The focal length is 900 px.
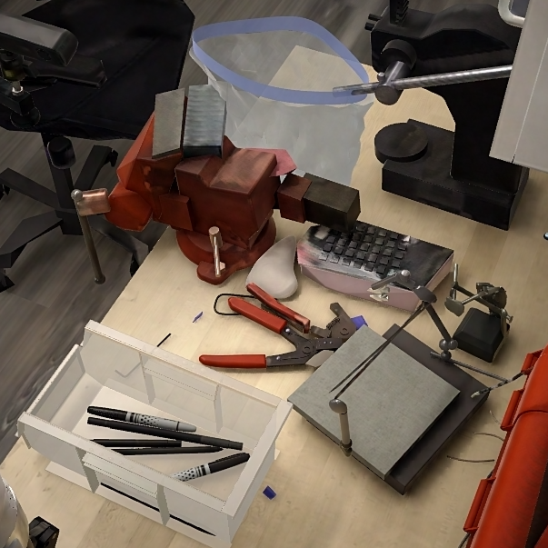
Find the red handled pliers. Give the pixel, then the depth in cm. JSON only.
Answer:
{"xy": [315, 349], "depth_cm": 115.0}

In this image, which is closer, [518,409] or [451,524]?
[518,409]

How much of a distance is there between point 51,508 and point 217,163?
0.48 metres

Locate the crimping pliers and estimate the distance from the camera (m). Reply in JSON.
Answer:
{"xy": [343, 322], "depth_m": 1.180}

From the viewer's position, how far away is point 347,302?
1.21 metres

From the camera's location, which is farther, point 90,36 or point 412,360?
point 90,36

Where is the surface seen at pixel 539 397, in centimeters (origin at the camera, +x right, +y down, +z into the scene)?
(25.9, 12.1, 87.8)

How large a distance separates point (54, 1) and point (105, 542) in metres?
1.72

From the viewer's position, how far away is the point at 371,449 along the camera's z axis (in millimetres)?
1031

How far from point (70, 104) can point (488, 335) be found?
129.4cm

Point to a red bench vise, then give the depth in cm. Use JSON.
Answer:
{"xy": [221, 215], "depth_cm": 120.1}

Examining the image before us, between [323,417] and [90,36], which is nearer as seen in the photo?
[323,417]

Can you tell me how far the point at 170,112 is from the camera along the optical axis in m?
1.21

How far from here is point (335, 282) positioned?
1.21 meters

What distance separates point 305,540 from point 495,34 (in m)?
0.64

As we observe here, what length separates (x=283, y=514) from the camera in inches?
40.22

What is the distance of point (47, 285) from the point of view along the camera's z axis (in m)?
2.41

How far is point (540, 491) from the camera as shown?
81.0 centimetres

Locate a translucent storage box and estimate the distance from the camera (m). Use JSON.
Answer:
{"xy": [105, 375], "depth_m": 1.102}

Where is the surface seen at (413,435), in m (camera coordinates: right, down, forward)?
(0.161, 0.188, 1.042)

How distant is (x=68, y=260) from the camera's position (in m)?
2.46

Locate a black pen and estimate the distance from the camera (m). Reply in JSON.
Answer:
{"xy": [174, 443], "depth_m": 1.065}
